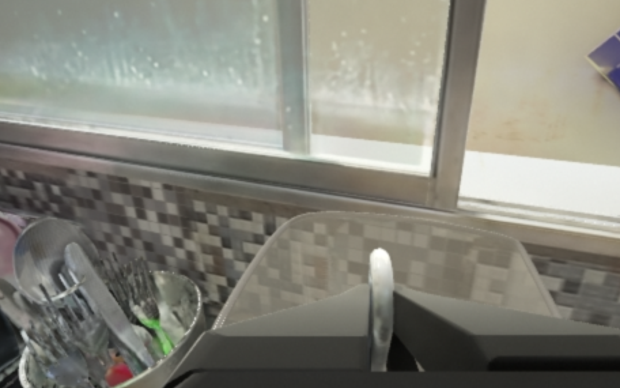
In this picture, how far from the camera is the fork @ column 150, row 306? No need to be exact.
33 centimetres
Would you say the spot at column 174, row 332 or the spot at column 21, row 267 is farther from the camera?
The spot at column 174, row 332
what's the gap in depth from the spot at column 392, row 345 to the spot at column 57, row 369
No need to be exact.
19 centimetres
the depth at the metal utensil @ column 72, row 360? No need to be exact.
29 centimetres
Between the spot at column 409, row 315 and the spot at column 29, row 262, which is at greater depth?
The spot at column 29, row 262
